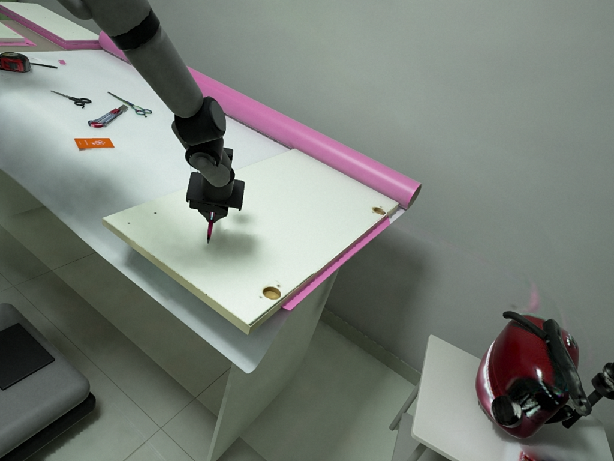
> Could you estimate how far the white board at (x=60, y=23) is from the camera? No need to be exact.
1.7 m
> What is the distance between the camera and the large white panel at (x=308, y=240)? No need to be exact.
1.0 m
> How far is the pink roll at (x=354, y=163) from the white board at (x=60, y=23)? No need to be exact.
1.4 m
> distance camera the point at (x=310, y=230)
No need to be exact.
1.0 m
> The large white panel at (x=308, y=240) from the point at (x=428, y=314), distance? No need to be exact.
0.9 m
